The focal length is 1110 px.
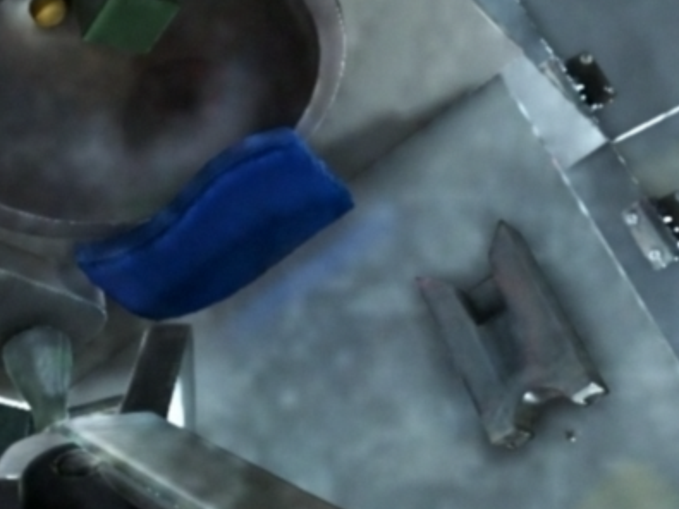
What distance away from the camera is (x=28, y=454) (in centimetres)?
12.5

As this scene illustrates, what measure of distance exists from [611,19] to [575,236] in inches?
15.05

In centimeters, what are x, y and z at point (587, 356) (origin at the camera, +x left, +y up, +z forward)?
(-9.1, -3.7, 41.3)

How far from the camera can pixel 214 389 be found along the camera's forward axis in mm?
512

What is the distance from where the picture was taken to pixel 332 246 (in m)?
0.50

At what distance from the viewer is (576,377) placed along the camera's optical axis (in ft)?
1.31

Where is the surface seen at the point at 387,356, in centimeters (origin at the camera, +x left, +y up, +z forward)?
(-2.0, -4.3, 46.6)

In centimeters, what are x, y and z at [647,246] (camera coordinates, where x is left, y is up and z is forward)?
(-18.7, 0.5, 68.1)

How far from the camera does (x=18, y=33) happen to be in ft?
1.44

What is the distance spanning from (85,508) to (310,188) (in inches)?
14.27

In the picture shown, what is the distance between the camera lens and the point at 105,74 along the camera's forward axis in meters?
0.47

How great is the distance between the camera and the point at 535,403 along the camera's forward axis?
0.42m

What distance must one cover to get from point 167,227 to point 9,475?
13.49 inches

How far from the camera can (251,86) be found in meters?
0.47

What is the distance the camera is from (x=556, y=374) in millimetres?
404
